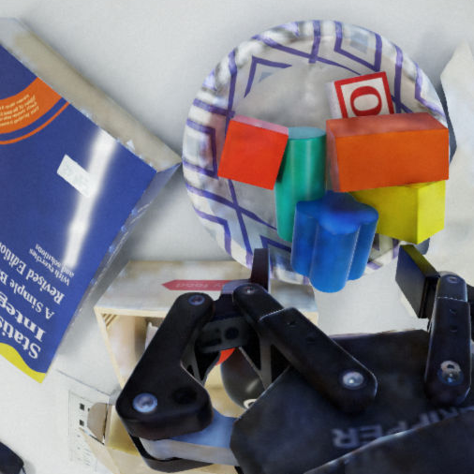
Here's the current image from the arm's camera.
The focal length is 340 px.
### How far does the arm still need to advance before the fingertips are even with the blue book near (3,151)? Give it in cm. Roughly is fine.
1 cm from the fingertips.

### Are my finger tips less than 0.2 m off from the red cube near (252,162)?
Yes.

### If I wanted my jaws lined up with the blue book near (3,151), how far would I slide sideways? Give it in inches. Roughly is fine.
8 in to the left, approximately.

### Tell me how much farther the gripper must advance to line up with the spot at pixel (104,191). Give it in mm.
Estimated 10 mm.

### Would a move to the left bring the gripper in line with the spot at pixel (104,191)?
Yes.

